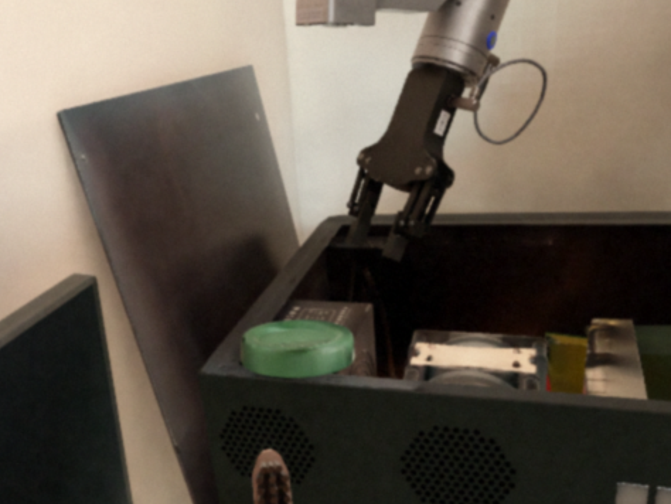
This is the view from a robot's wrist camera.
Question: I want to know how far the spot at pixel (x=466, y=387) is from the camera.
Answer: About 41.3 cm.

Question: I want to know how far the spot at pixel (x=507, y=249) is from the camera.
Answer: About 71.4 cm.

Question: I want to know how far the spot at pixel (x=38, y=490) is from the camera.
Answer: About 22.2 cm.

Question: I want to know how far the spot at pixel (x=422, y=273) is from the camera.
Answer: About 74.4 cm.

